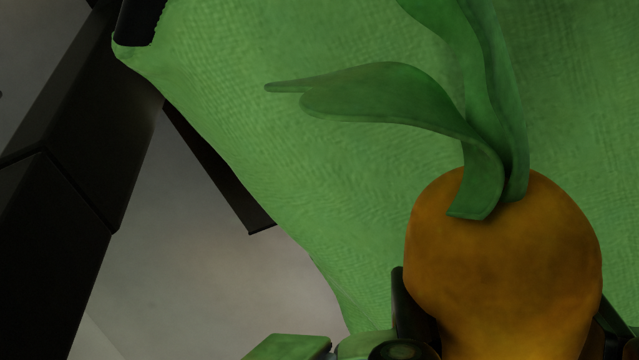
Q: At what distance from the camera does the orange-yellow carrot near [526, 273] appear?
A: 5.0in
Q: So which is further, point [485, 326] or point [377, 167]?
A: point [377, 167]
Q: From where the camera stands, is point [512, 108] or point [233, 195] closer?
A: point [512, 108]
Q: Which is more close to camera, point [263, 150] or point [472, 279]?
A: point [472, 279]
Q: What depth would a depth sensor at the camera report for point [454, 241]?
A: 5.2in
